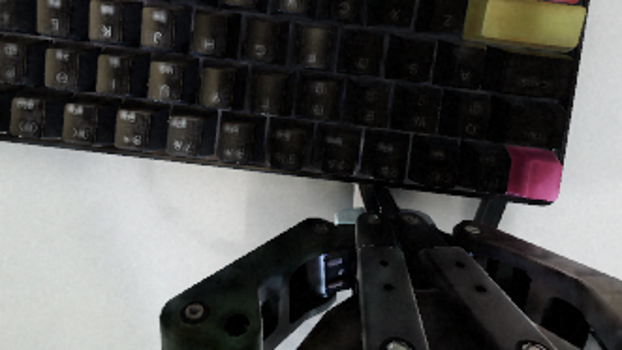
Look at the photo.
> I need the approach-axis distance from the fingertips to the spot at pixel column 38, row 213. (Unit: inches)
0.4 in
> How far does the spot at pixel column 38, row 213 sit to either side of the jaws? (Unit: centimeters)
left 15.8 cm
